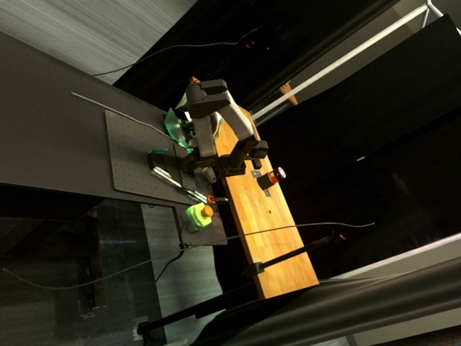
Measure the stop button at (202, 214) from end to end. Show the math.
Physical span ≈ 9.1 cm
Edge pixels: (189, 222), (212, 209)
Apparent span = sqrt((212 - 189)^2 + (222 - 209)^2) = 26 px
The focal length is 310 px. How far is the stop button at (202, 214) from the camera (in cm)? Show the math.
Distance from the camera = focal length * physical span / apparent span = 310 * 9.1 / 26 = 108.5 cm
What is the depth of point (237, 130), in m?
1.028
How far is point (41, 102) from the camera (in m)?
0.866
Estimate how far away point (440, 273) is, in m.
1.089
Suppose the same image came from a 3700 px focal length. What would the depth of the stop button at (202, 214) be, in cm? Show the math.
Distance from the camera = focal length * physical span / apparent span = 3700 * 9.1 / 26 = 1295.0 cm
